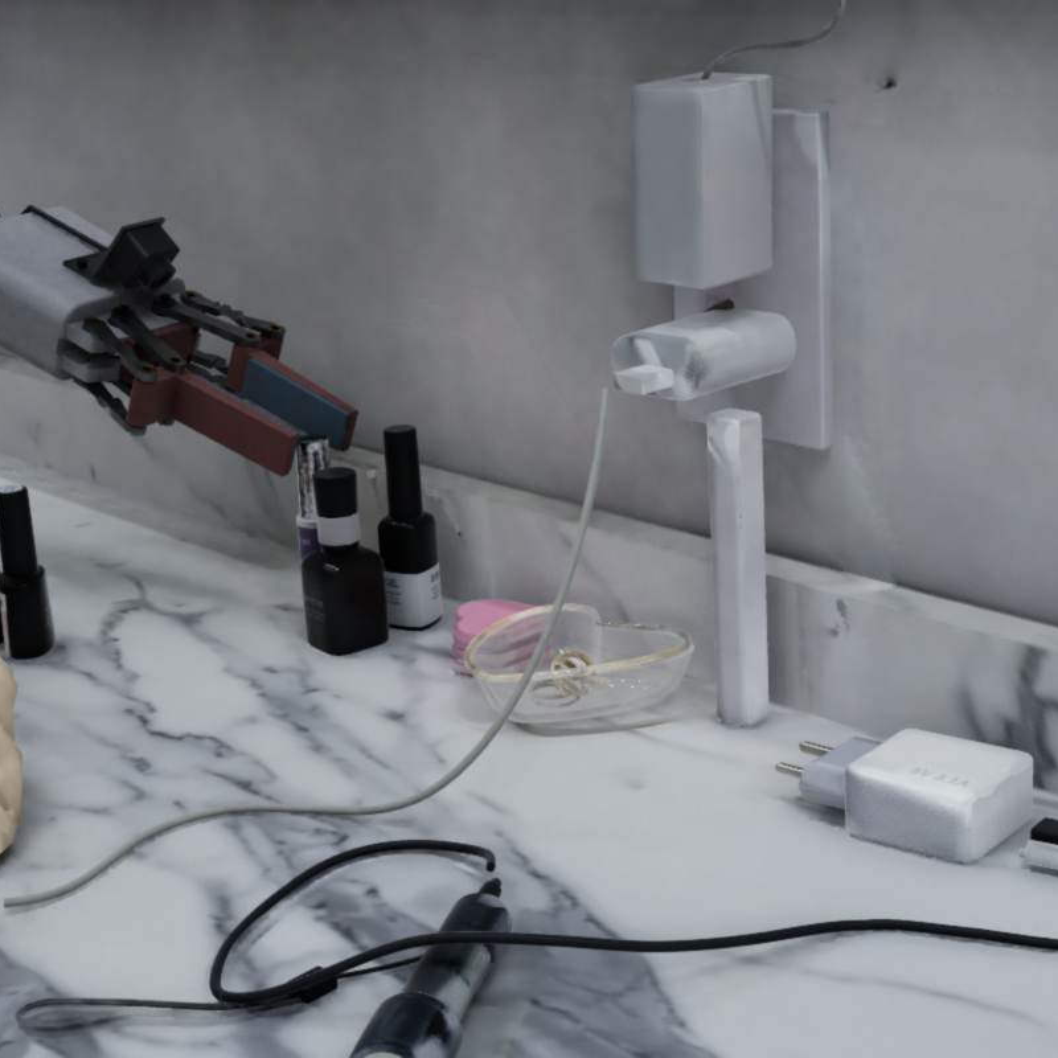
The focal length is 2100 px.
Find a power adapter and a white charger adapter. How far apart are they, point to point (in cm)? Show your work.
Power adapter: pixel (729, 126), depth ≈ 77.1 cm
White charger adapter: pixel (917, 808), depth ≈ 71.1 cm
Gap in the image plane ≈ 24.9 cm
Depth gap = 77.1 - 71.1 = 6.0 cm
Distance = √(gap in the image plane² + depth gap²) = √(24.9² + 6.0²) = 25.6 cm
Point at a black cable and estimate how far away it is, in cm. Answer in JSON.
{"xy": [413, 942], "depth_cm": 62.2}
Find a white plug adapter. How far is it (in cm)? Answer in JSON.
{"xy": [665, 368], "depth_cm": 78.5}
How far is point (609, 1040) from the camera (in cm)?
61.5
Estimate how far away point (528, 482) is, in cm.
96.2
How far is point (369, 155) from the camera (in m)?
0.989
